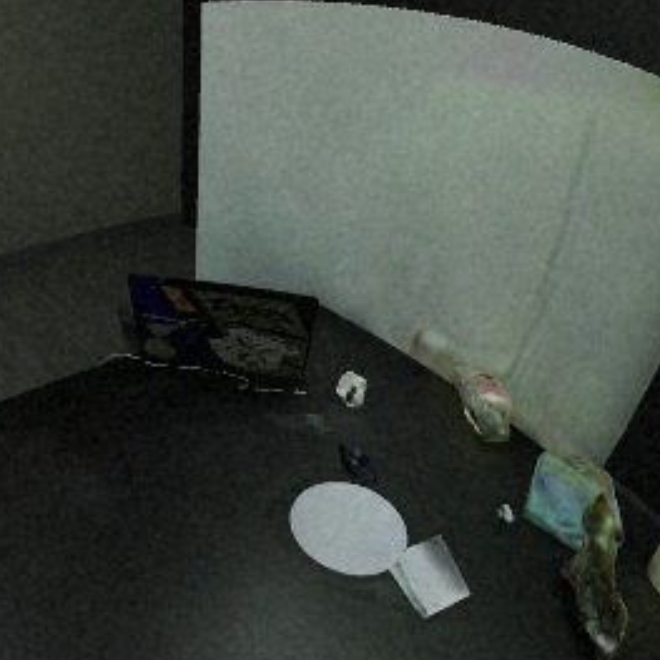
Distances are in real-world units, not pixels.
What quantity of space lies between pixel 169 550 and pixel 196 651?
5.90 inches

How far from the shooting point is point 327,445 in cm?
89.8

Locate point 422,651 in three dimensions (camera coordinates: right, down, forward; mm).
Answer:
(133, 366, 597)

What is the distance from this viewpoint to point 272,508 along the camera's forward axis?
0.75 metres

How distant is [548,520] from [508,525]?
7.7cm

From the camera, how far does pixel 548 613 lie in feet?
2.28

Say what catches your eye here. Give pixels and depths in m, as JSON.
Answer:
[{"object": "laptop", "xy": [284, 345], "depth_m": 0.978}]

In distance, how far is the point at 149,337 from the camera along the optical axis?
3.218 feet

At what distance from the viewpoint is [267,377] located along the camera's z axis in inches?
40.88

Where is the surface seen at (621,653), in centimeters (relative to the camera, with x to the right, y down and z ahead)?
(46.0, 40.2, 66.2)

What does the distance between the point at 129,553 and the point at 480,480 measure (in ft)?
1.92

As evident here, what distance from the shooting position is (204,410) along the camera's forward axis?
0.91 meters

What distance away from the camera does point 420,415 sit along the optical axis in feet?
3.41

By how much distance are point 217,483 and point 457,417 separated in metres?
0.51

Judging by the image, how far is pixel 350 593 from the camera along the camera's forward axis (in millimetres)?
649
